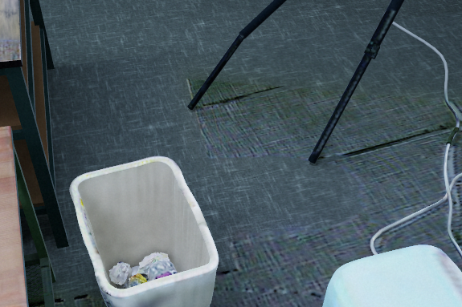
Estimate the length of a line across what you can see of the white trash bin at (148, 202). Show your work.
Actual size ≈ 22.2 cm
Opposite edges: (98, 283), (214, 244)
Size in pixels = sqrt((214 - 98)^2 + (283 - 244)^2) = 122 px
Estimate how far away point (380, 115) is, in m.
2.130
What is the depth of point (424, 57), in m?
2.364
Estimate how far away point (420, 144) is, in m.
2.039
